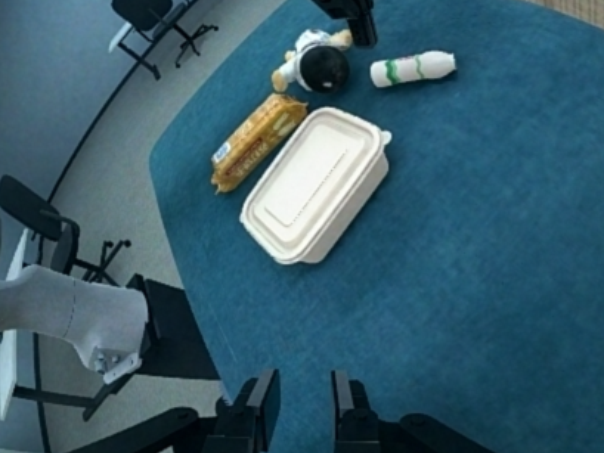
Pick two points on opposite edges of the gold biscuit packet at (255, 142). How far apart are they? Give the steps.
True span ≈ 6.2 cm
Edges: (240, 127), (267, 154)
Span in pixels = √((267 − 240)² + (154 − 127)²) = 38 px
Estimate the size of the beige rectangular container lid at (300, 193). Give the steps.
True span ≈ 18.3 cm
Edges: (261, 246), (357, 118)
Span in pixels = √((357 − 261)² + (246 − 118)²) = 160 px
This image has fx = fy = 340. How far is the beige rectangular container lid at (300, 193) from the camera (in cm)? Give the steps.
Distance from the camera = focal length × true span / span in pixels = 340 × 18.3 / 160 = 38.9 cm
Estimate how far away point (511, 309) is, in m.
0.265
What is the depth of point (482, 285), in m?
0.290
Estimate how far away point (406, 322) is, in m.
0.314
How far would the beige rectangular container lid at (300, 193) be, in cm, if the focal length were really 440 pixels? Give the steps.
Distance from the camera = focal length × true span / span in pixels = 440 × 18.3 / 160 = 50.3 cm
